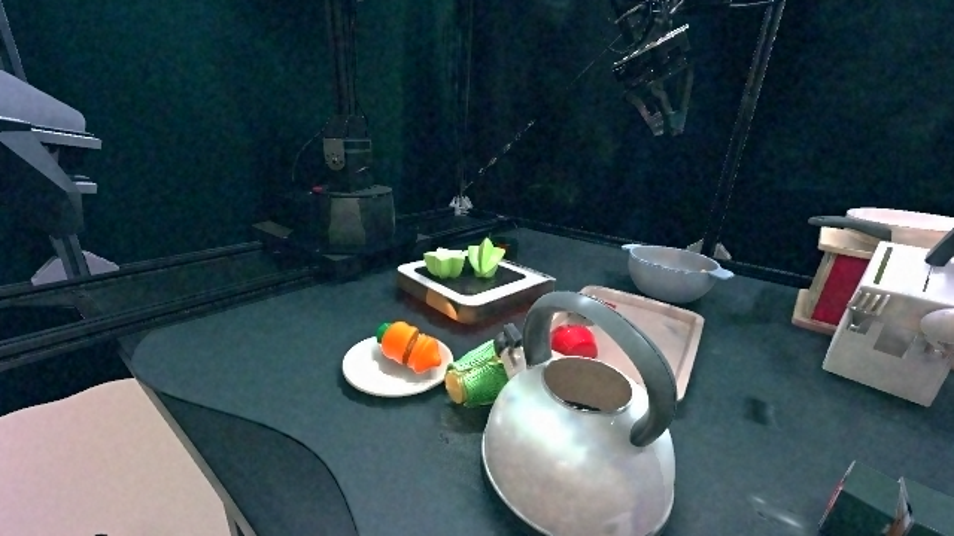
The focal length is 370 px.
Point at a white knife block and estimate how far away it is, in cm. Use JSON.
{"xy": [878, 359], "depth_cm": 34.8}
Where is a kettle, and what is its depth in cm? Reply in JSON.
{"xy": [610, 475], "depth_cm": 19.0}
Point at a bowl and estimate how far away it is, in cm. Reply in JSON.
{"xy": [678, 283], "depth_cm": 49.8}
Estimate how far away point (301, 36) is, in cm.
69.4
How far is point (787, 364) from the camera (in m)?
0.394
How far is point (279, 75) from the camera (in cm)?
68.5
